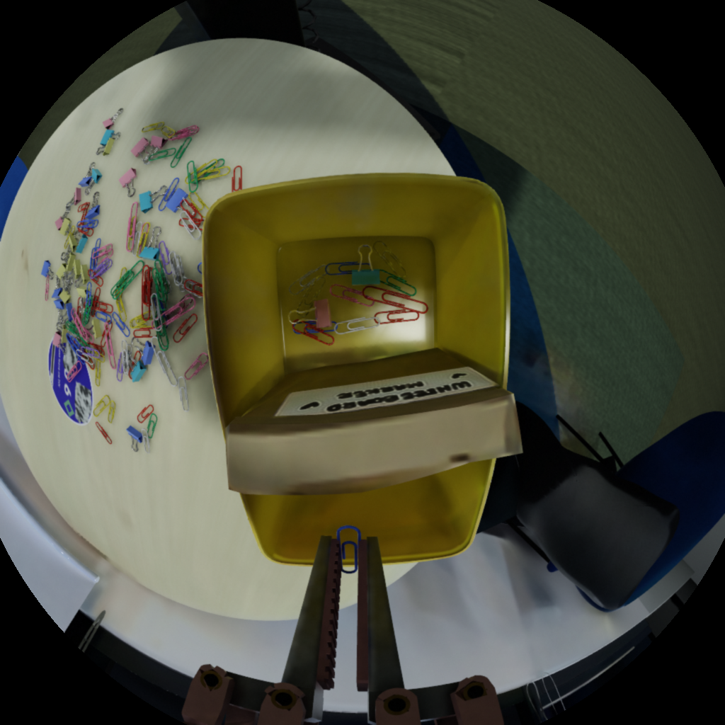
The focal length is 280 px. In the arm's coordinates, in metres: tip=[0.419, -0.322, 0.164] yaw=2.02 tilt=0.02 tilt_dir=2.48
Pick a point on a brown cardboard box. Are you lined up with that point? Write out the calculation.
Brown cardboard box: at (379, 425)
Spot straight below the gripper: (352, 420)
Gap right in the image ≈ 0.012 m
Gap up in the image ≈ 0.048 m
Image right, in the arm's axes = (cos(yaw), sin(yaw)) = (cos(2.02), sin(2.02)) = (-0.434, 0.901)
Image up, in the arm's axes = (-sin(yaw), cos(yaw)) = (-0.901, -0.434)
Move = gap right * image right + gap up * image up = 0.012 * (-0.434, 0.901) + 0.048 * (-0.901, -0.434) = (-0.048, -0.010) m
New position = tip + move = (0.419, -0.322) + (-0.048, -0.010) = (0.371, -0.332) m
Distance to move = sqrt((-0.048)^2 + (-0.010)^2) = 0.049 m
Lined up (within 0.02 m)? 0.049 >= 0.02, so no
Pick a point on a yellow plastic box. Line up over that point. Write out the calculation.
Yellow plastic box: at (462, 238)
Spot straight below the gripper: (352, 420)
Gap right in the image ≈ 0.064 m
Gap up in the image ≈ 0.131 m
Image right, in the arm's axes = (cos(yaw), sin(yaw)) = (cos(2.02), sin(2.02)) = (-0.434, 0.901)
Image up, in the arm's axes = (-sin(yaw), cos(yaw)) = (-0.901, -0.434)
Move = gap right * image right + gap up * image up = 0.064 * (-0.434, 0.901) + 0.131 * (-0.901, -0.434) = (-0.146, 0.001) m
New position = tip + move = (0.419, -0.322) + (-0.146, 0.001) = (0.273, -0.321) m
Distance to move = sqrt((-0.146)^2 + 0.001^2) = 0.146 m
Lined up to begin with (within 0.02 m)? 0.146 >= 0.02, so no
